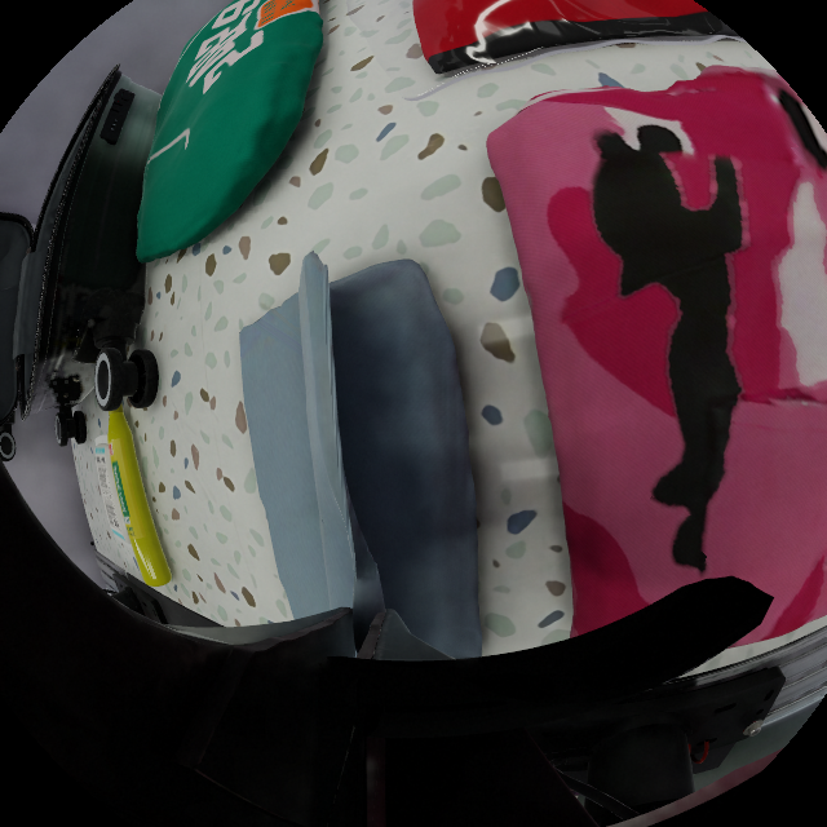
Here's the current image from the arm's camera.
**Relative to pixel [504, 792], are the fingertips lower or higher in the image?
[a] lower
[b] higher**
b

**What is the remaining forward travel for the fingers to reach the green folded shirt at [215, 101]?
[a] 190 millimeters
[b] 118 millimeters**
b

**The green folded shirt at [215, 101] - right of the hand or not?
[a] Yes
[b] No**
b

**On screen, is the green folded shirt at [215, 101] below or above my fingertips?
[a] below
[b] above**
b

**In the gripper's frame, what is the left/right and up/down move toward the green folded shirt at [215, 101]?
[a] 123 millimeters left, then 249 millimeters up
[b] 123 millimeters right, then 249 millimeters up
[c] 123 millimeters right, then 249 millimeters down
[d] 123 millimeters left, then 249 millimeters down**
a

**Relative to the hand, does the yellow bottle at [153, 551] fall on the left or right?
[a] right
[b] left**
b

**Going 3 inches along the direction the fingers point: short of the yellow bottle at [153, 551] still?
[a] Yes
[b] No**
a

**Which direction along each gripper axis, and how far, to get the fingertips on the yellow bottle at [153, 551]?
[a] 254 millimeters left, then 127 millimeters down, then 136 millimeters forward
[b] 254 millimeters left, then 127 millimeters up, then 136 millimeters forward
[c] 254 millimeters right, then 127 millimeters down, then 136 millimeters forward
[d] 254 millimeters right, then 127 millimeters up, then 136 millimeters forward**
a

